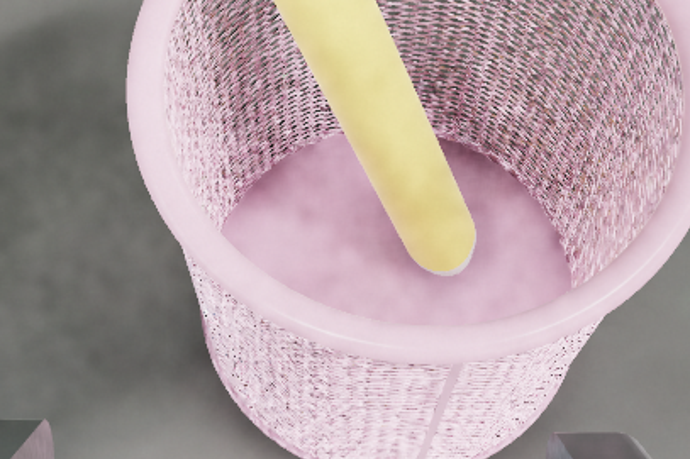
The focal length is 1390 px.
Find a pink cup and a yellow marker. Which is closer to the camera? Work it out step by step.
Pink cup: pixel (317, 266), depth ≈ 30.3 cm
Yellow marker: pixel (355, 56), depth ≈ 23.3 cm
Compare the depths: 23.3 < 30.3
Answer: yellow marker
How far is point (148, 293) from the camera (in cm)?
30.4
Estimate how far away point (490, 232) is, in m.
0.306
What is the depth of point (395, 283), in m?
0.302
